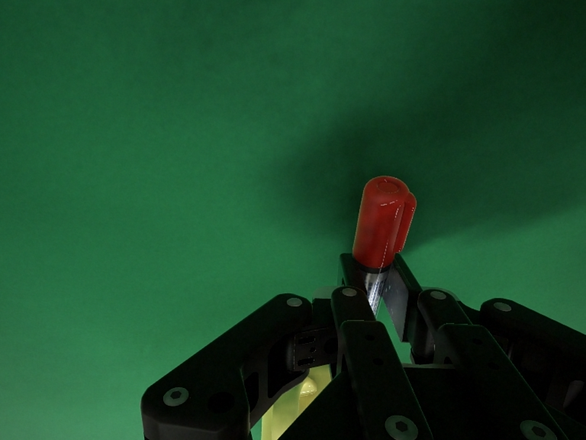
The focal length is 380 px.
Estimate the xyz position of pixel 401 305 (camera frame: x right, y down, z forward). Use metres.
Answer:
(0.040, 0.032, 0.140)

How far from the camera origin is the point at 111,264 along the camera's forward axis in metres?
0.193

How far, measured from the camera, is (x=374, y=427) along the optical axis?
69 millimetres

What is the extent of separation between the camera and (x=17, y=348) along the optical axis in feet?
0.815

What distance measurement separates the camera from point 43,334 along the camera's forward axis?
237 mm

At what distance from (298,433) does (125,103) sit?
0.397 feet

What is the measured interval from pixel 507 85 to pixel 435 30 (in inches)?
1.35

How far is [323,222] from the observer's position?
173mm

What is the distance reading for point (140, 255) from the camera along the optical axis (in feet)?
0.618

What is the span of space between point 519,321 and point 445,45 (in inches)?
3.50

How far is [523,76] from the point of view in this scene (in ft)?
0.419

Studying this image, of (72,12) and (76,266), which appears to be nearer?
(72,12)

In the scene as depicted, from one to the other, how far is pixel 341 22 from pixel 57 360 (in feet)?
0.909

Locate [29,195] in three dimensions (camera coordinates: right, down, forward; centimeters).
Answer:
(-11.5, -1.1, 16.4)

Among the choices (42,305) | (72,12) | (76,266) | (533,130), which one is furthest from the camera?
(42,305)

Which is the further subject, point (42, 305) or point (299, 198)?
point (42, 305)

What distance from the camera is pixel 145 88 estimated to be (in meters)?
0.132
